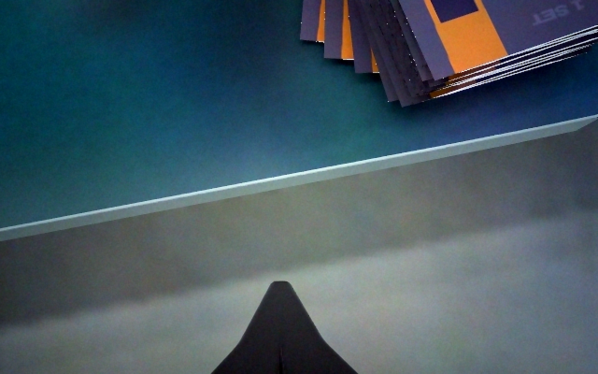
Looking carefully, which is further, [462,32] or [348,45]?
[348,45]

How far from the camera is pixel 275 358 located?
0.075 meters

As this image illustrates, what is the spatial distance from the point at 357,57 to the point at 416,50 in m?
0.069

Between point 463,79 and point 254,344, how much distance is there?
9.38 inches

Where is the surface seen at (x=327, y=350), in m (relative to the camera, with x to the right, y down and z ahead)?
(0.005, 0.027, 0.077)

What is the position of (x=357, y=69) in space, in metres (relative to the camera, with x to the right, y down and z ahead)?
(0.041, -0.083, 0.327)

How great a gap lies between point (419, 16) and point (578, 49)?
0.130m

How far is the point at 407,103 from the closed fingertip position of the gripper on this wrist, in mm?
222

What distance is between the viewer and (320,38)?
13.43 inches

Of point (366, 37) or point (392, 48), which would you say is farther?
point (366, 37)

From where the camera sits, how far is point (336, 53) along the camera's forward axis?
1.096ft

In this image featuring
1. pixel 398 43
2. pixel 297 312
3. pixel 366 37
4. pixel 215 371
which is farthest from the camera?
pixel 366 37

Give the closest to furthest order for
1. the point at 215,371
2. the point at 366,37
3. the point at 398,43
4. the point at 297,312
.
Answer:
the point at 215,371 → the point at 297,312 → the point at 398,43 → the point at 366,37

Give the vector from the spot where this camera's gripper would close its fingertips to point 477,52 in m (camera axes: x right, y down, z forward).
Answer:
(0.105, -0.104, 0.142)

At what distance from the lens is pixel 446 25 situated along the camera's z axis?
263 mm

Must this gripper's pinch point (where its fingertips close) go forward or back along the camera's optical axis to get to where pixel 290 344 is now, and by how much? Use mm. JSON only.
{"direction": "back", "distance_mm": 38}

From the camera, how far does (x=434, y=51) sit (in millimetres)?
260

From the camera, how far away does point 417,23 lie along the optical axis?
0.863 ft

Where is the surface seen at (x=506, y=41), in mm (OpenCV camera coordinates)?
(118, -82, 262)

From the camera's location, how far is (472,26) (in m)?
0.263

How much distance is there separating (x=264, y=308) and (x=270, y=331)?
11 millimetres

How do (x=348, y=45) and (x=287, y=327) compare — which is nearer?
(x=287, y=327)

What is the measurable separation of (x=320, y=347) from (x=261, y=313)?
1.9 cm

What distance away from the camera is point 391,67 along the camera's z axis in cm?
31.3

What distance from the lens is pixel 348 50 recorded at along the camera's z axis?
0.335 metres
